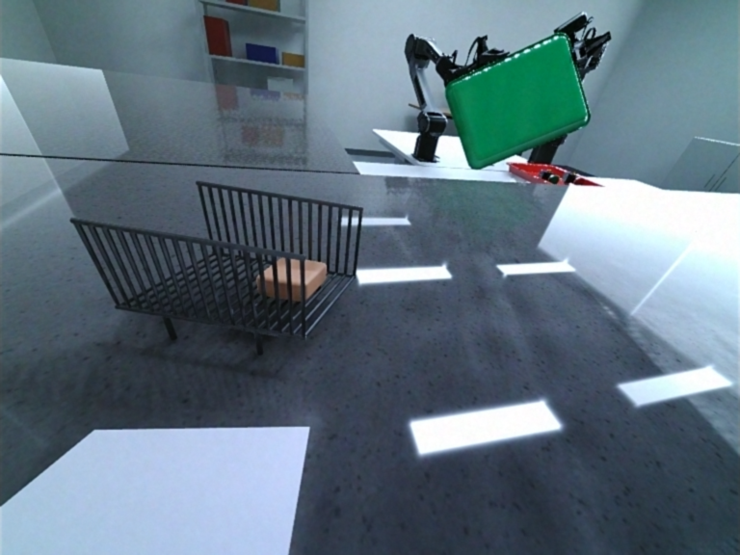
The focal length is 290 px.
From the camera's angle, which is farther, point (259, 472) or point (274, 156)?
point (274, 156)

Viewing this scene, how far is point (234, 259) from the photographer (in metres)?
0.152

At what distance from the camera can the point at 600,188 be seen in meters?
0.697

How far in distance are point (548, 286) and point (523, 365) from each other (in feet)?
0.435

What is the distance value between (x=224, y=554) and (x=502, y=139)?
90.5 centimetres

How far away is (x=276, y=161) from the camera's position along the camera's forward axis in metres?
0.553

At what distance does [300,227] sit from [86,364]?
155mm

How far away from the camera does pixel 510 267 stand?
0.332 meters

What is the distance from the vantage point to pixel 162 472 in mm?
132

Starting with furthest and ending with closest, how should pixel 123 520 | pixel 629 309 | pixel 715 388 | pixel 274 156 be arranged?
pixel 274 156 → pixel 629 309 → pixel 715 388 → pixel 123 520

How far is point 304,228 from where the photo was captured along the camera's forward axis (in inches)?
13.75

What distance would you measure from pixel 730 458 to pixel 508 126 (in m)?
0.788

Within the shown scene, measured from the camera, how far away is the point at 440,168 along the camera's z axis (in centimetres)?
107.1

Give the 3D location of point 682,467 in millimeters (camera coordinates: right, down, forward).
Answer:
(180, 109, 167)

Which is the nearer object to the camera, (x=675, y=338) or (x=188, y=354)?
(x=188, y=354)

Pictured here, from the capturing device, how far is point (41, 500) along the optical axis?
0.390 feet

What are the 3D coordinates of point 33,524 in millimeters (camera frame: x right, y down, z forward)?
(-131, 96, 113)

